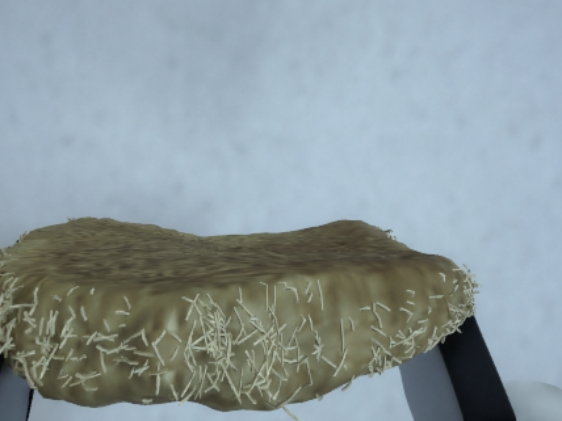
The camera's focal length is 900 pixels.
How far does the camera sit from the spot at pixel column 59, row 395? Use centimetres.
About 11.4 centimetres

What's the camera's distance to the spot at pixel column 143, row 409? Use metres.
About 0.279 metres

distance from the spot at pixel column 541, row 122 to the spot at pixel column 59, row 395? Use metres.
About 0.203 metres

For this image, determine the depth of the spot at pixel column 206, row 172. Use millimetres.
About 276 millimetres

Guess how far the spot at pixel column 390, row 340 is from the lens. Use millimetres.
About 120 millimetres

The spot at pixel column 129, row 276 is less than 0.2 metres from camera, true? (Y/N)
Y

